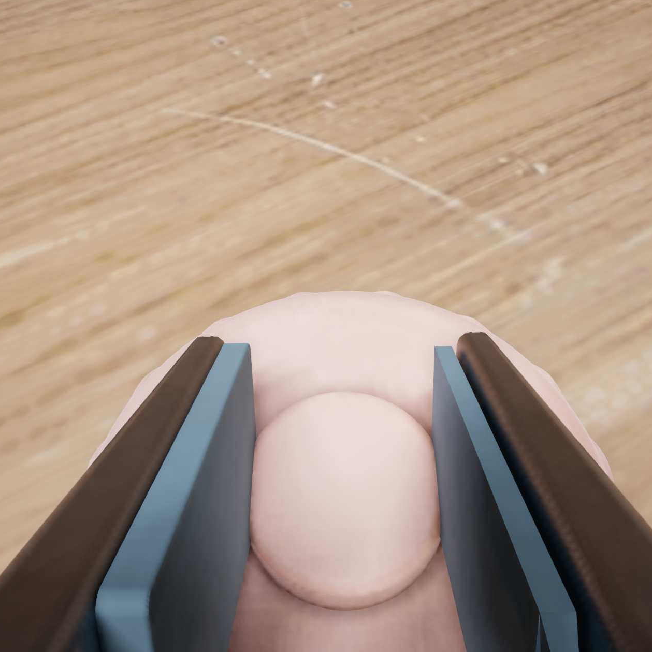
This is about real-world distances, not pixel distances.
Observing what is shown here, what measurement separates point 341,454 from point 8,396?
98 millimetres

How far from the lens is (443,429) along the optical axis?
0.069 m

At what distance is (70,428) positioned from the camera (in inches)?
5.45

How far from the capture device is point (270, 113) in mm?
190

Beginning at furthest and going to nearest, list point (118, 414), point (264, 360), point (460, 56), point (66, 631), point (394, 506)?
point (460, 56)
point (118, 414)
point (264, 360)
point (394, 506)
point (66, 631)

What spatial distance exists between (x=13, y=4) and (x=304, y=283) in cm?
16.0

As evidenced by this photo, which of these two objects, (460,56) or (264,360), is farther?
(460,56)

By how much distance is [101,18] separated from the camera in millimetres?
218

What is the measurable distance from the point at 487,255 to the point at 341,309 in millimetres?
74

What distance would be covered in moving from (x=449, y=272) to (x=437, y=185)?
2.9cm

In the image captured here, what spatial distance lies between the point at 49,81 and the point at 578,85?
164 millimetres

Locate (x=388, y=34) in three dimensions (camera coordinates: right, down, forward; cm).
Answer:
(2.0, -9.5, 20.9)

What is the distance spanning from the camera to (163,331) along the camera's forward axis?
15.1 centimetres

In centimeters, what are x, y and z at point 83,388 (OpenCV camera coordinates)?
(-5.4, 1.4, 14.3)

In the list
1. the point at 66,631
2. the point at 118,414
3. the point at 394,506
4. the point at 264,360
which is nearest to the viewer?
the point at 66,631

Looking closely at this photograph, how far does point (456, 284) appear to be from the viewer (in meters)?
0.156

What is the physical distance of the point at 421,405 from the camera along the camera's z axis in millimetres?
89

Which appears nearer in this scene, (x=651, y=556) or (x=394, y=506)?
(x=651, y=556)

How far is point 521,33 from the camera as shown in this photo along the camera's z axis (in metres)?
0.208

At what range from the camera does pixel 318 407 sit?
80 mm

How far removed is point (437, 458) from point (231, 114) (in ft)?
0.479

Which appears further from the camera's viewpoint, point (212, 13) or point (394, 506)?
point (212, 13)

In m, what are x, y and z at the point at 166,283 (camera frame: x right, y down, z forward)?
(-0.040, -0.011, 0.158)
